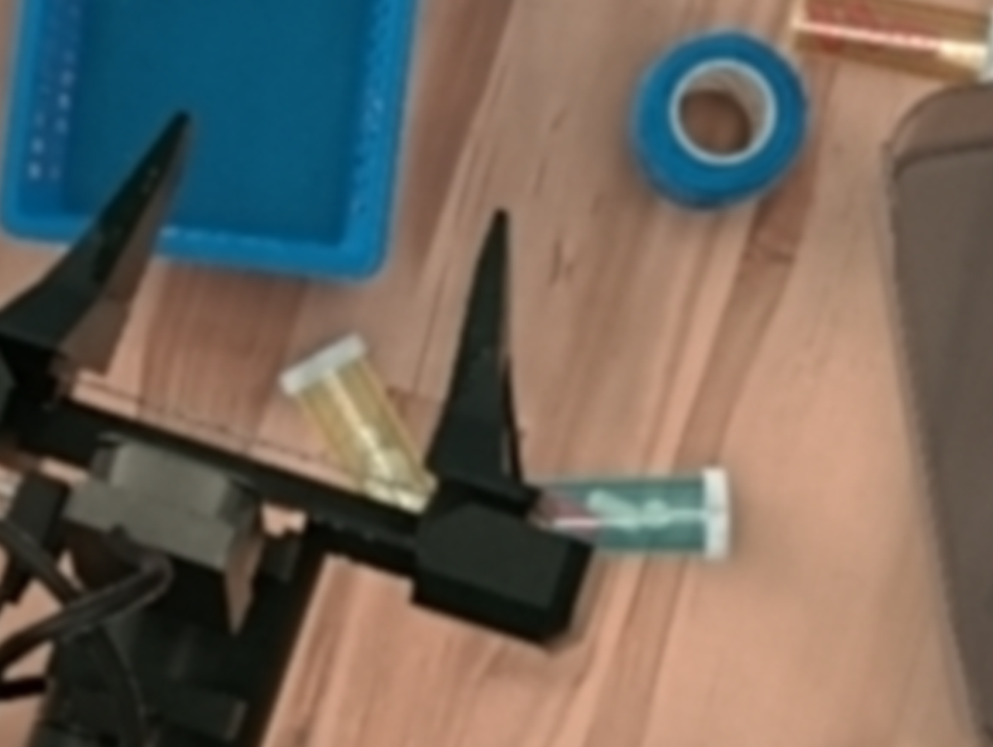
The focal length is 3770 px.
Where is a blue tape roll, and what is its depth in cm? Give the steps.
Position in the image: (720, 59)
Edge pixels: (651, 187), (780, 58)
Size in pixels = √((780 - 651)² + (187 - 58)²) = 182 px
Real size ≈ 5.6 cm
Distance from the camera = focal length × real size / size in pixels = 3770 × 5.6 / 182 = 116.0 cm
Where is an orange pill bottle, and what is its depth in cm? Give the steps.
Position in the image: (833, 35)
Edge pixels: (791, 13), (985, 52)
Size in pixels = √((985 - 791)² + (52 - 13)²) = 198 px
Real size ≈ 5.7 cm
Distance from the camera = focal length × real size / size in pixels = 3770 × 5.7 / 198 = 108.5 cm
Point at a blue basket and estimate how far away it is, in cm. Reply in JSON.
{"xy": [244, 32], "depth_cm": 113.4}
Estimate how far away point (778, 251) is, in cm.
112.3
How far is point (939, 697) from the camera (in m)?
1.113
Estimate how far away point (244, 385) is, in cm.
113.1
